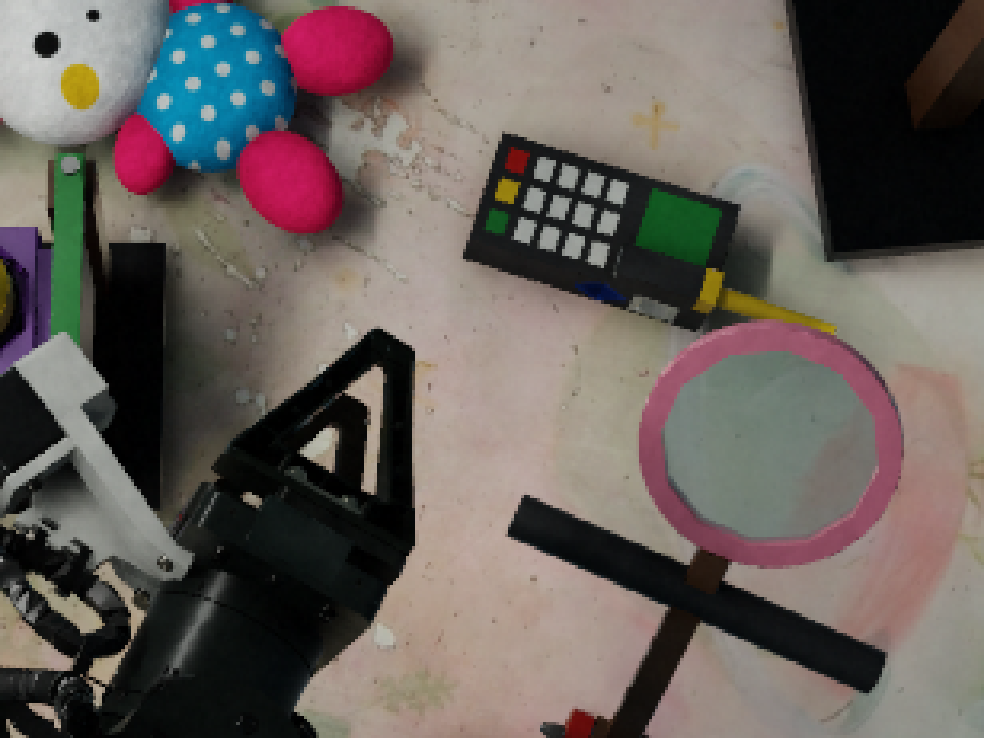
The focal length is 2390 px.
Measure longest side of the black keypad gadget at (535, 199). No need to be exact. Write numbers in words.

Twelve centimetres

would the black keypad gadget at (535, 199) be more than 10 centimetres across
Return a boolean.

False

